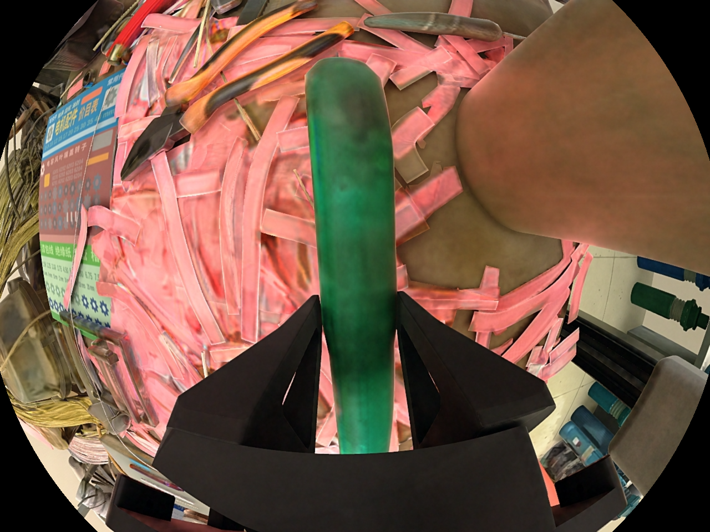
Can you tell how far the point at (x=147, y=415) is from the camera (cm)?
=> Maybe 18.0 cm.
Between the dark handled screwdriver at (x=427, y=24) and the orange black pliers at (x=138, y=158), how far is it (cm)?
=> Around 22.3 cm.
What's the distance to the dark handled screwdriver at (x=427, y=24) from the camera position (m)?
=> Around 0.112 m.
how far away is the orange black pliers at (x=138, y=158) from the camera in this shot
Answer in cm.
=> Somewhere near 12.6 cm.
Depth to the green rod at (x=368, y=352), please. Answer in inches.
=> I'd say 4.0 in.
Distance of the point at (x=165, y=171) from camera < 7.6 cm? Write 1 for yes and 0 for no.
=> 0
